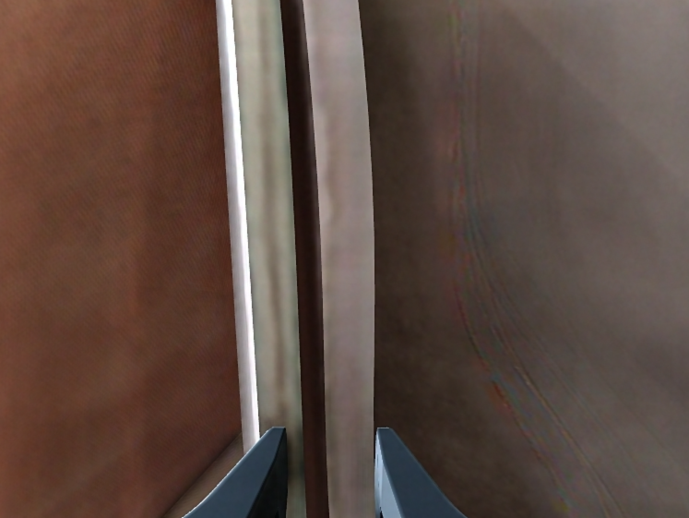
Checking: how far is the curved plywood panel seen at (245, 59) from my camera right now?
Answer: 9.9 cm
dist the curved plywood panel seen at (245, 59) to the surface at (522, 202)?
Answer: 17.3 cm
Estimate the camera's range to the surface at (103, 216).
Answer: 24.4 cm
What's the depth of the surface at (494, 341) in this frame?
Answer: 29.0 cm
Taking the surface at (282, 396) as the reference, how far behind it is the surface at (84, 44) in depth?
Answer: 9.6 cm
